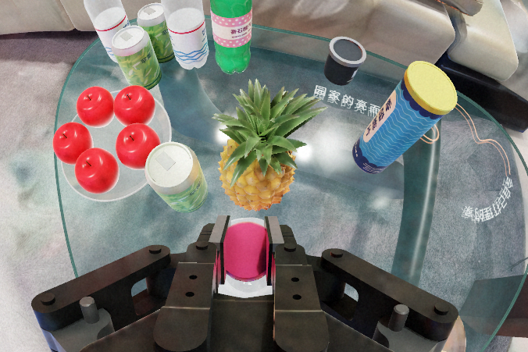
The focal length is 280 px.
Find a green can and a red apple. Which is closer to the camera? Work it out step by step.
Green can: pixel (176, 176), depth ≈ 31.3 cm
Red apple: pixel (137, 105), depth ≈ 40.0 cm
Compare the depths: 31.3 < 40.0
Closer to the camera: green can
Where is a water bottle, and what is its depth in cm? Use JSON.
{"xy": [193, 52], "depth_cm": 46.1}
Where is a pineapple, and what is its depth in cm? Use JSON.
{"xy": [258, 182], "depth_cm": 31.3}
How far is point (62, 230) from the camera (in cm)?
75.7
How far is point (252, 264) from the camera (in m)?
0.129
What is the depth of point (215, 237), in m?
0.122
